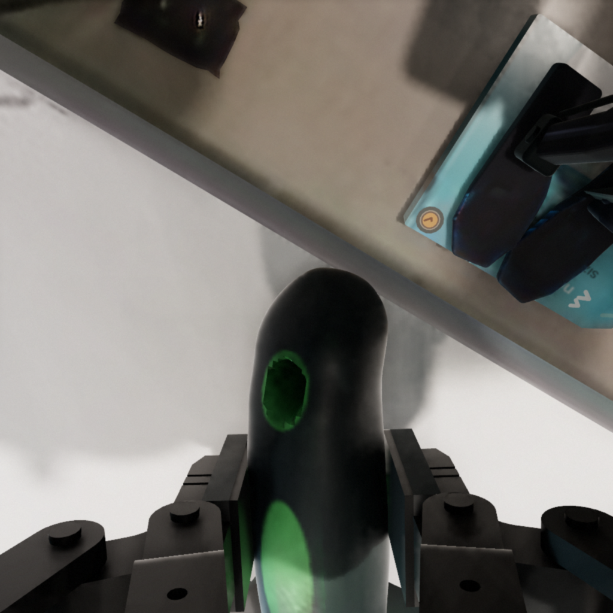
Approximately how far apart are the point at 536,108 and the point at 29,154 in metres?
0.731

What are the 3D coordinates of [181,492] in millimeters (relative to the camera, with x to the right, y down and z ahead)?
(-25, 37, 130)

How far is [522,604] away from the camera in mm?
75

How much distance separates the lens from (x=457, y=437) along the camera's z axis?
0.177m

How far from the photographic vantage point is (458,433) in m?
0.176

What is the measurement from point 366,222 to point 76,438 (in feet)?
2.537

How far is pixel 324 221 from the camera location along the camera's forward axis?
3.075 ft

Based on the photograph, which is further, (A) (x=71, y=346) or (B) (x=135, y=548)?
(A) (x=71, y=346)

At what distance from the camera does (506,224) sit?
0.841m

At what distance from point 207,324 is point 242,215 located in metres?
0.031

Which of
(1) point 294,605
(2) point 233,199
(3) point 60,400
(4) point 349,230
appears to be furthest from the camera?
(4) point 349,230

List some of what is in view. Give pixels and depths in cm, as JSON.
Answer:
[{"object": "garden trowel", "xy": [341, 486], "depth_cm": 12.5}]

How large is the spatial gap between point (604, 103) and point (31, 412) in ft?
2.132

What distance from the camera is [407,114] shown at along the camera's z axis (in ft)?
2.854

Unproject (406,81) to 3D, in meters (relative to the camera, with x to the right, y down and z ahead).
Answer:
(0.131, -0.294, 0.854)

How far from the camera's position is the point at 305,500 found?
12.4 cm

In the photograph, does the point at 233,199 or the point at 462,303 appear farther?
the point at 462,303

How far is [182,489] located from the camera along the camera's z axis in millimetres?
132
